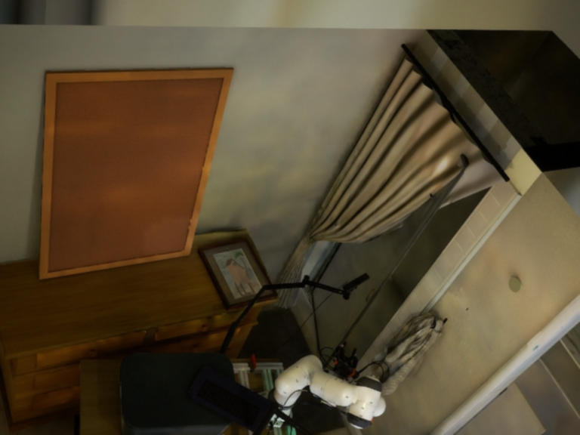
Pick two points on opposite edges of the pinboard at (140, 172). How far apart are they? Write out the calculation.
True span: about 76.1 cm
Opposite edges: (42, 170), (208, 175)
Apparent span = sqrt((208 - 42)^2 + (175 - 170)^2) = 166 px
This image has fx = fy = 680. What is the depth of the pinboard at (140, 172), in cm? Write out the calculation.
Depth = focal length * true span / apparent span = 680 * 76.1 / 166 = 311.7 cm
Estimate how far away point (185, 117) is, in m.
2.94
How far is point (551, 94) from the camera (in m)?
3.67
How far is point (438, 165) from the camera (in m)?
3.08
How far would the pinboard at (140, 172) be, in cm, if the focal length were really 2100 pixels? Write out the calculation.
Depth = focal length * true span / apparent span = 2100 * 76.1 / 166 = 962.7 cm
